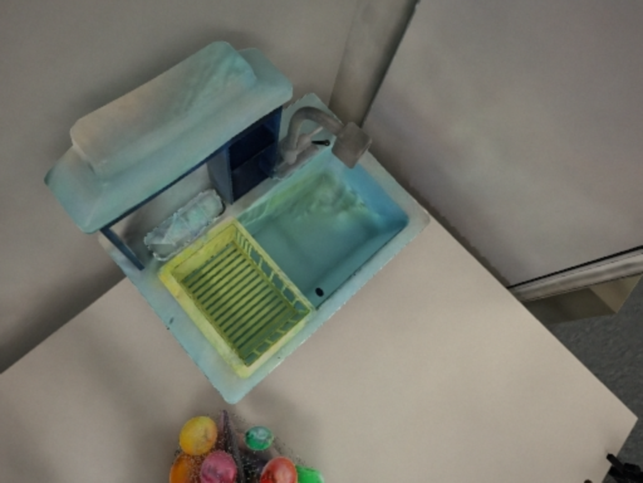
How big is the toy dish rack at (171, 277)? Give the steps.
Actual span ≈ 18.4 cm
Edges: (190, 244), (281, 346)
Apparent span = √((281 − 190)² + (346 − 244)²) = 137 px
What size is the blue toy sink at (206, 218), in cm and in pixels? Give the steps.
Actual span ≈ 33.4 cm
Edges: (132, 282), (331, 113)
Apparent span = √((331 − 132)² + (282 − 113)²) = 261 px
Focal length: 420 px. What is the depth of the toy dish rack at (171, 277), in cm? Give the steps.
Distance from the camera = focal length × actual span ÷ apparent span = 420 × 18.4 ÷ 137 = 56.4 cm
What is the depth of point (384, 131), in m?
0.83
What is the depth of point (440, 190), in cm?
81.6
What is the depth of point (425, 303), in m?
0.72
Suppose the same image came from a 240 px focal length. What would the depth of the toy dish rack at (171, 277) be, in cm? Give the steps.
Distance from the camera = focal length × actual span ÷ apparent span = 240 × 18.4 ÷ 137 = 32.2 cm
